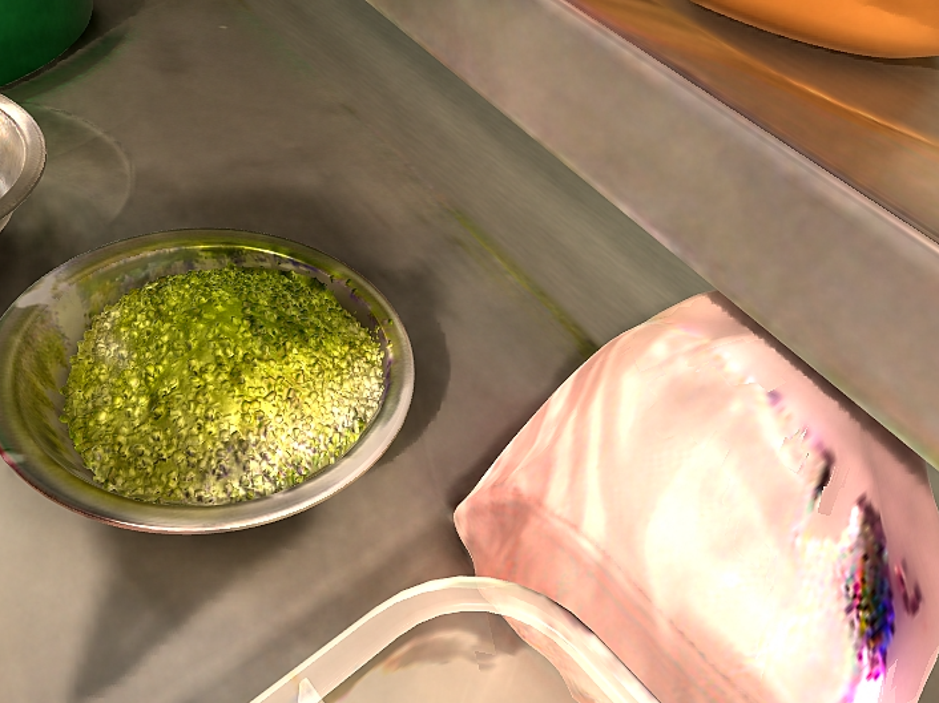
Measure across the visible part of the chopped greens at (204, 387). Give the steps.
Physical span ≈ 14.3 cm
Edge pixels: (59, 419), (378, 351)
Span in pixels = √((378 − 59)² + (419 − 351)²) = 326 px
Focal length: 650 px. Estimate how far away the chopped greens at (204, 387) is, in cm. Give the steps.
Depth = focal length × physical span / span in pixels = 650 × 14.3 / 326 = 28.5 cm
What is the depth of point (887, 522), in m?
0.219
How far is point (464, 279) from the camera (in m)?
0.445
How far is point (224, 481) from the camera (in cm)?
26.6
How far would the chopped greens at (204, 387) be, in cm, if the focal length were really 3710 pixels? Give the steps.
Depth = focal length × physical span / span in pixels = 3710 × 14.3 / 326 = 162.7 cm
